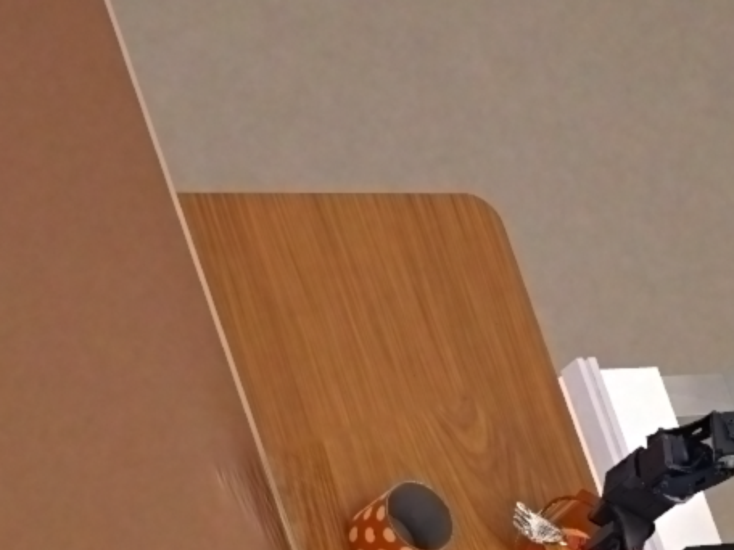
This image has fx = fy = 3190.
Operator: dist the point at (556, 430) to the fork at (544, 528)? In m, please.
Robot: 0.14
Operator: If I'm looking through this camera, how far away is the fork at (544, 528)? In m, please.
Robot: 2.51
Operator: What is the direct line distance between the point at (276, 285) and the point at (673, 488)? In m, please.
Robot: 0.38
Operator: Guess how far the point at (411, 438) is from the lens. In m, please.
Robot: 2.54
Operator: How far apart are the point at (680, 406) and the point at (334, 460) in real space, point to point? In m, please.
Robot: 0.43
